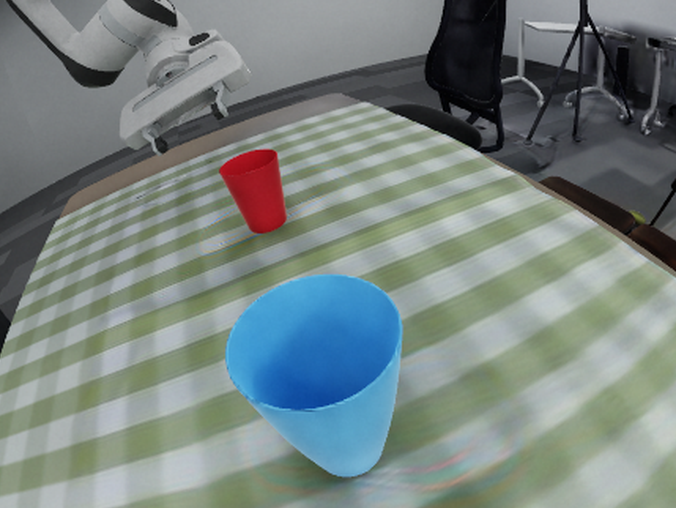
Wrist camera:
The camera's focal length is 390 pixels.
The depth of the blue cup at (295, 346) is 20.8 cm.
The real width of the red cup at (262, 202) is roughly 5.8 cm.
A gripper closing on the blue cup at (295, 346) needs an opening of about 8.4 cm.
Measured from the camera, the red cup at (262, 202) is 41.5 cm away.
